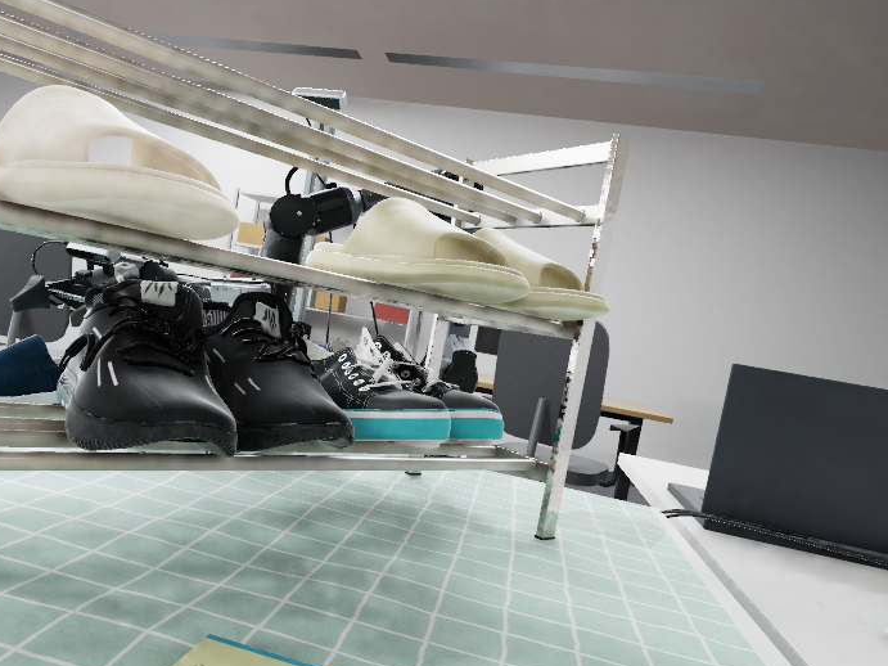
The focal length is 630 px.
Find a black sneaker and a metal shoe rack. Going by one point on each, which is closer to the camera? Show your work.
Black sneaker: at (130, 406), depth ≈ 38.0 cm
Metal shoe rack: at (352, 156), depth ≈ 53.4 cm
Comparison: 38.0 < 53.4
Closer: black sneaker
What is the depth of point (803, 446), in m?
0.841
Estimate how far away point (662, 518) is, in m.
0.806
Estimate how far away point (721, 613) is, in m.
0.514
